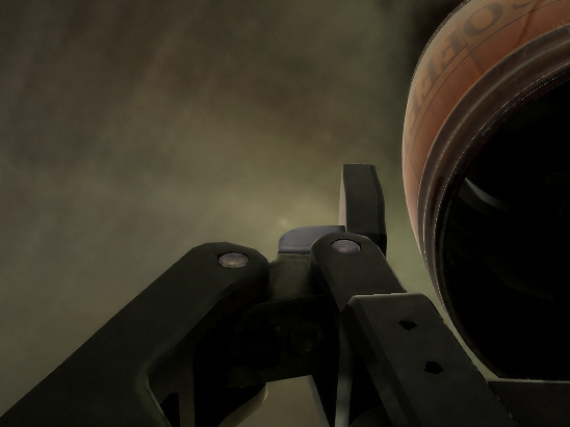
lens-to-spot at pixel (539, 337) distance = 202 mm
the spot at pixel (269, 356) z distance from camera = 124 mm
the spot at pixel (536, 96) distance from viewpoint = 141 mm
